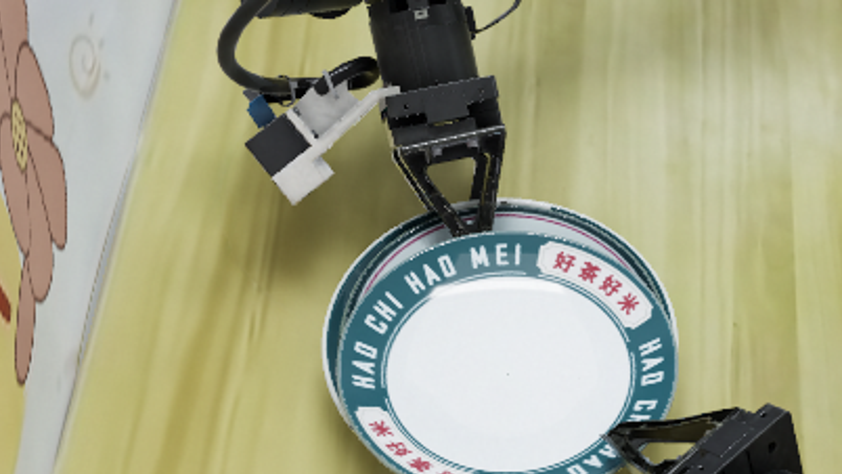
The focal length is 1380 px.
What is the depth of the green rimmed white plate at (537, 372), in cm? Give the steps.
True size ≈ 18.8 cm
Edges: (337, 368), (678, 368)
Apparent size = 678 - 337 = 341 px
Distance from the camera = focal length · true size / apparent size = 1380 · 18.8 / 341 = 76.1 cm
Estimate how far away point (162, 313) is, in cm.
84.9
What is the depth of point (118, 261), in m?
0.867
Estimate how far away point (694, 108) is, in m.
0.961
